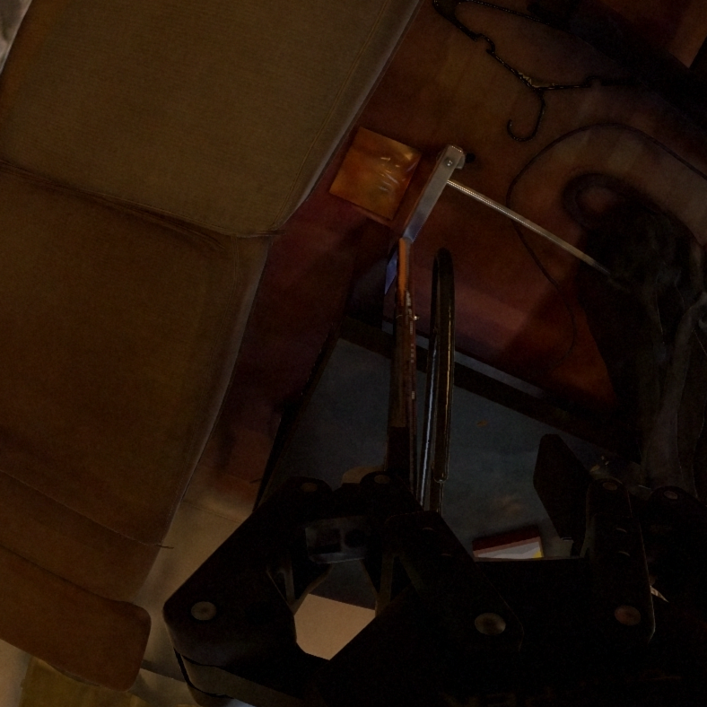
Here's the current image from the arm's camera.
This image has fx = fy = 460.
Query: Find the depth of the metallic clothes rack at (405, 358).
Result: Approx. 0.449m.
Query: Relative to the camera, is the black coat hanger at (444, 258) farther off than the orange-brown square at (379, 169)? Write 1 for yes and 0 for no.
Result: 0
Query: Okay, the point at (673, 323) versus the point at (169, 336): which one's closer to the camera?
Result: The point at (169, 336).
